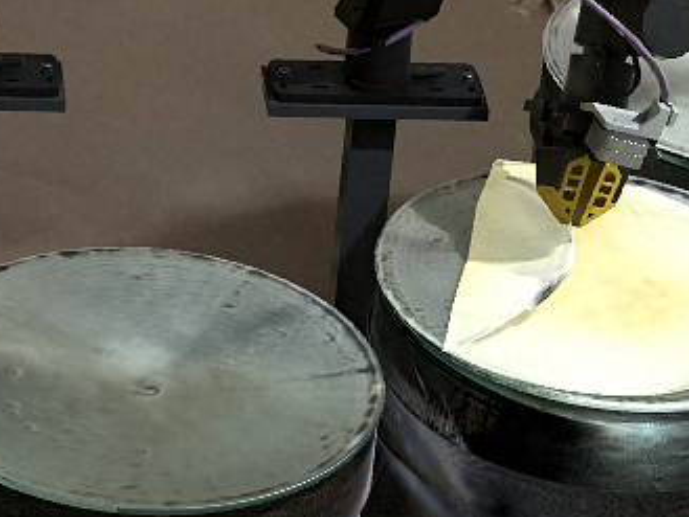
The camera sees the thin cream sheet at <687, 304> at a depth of 3.55 m.
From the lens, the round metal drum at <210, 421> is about 3.31 m away.
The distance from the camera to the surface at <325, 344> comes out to 3.41 m.
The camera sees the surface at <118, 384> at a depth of 3.35 m.
